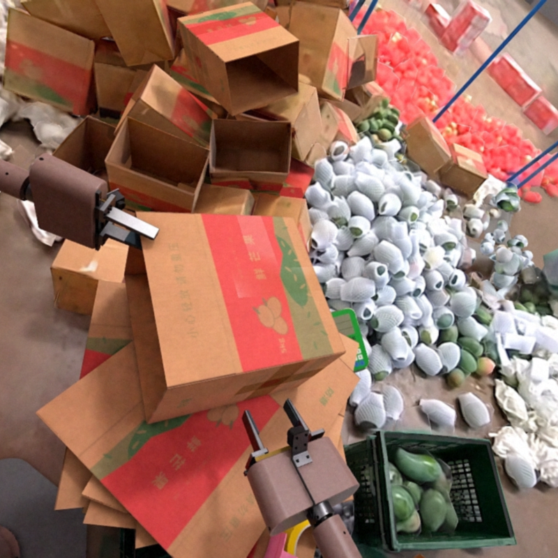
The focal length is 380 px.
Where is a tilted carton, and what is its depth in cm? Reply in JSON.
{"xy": [256, 52], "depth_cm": 122.6}
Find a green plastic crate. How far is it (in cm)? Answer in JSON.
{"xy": [494, 531], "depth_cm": 141.9}
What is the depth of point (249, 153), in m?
1.711
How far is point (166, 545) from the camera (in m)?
0.573
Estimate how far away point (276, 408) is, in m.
0.758
